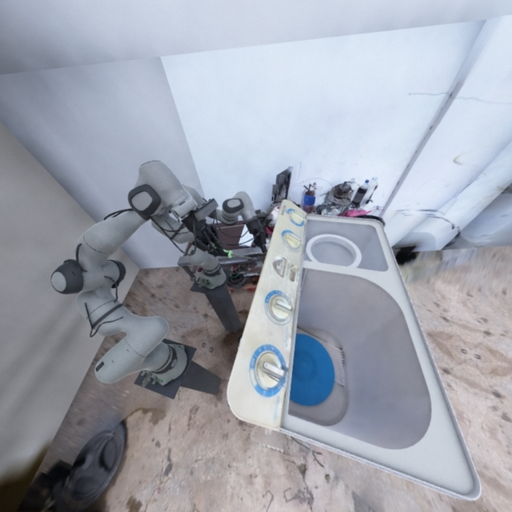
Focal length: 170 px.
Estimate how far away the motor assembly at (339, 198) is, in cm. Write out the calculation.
Physical size ≈ 26.3 cm
Opposite edges: (338, 184), (341, 212)
Apparent size = √((341 − 338)² + (212 − 184)²) = 28 px
Distance = focal length × physical size ÷ apparent size = 170 × 26.3 ÷ 28 = 159.7 cm
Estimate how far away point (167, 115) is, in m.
1.268
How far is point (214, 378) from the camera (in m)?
1.432
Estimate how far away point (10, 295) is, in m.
1.256
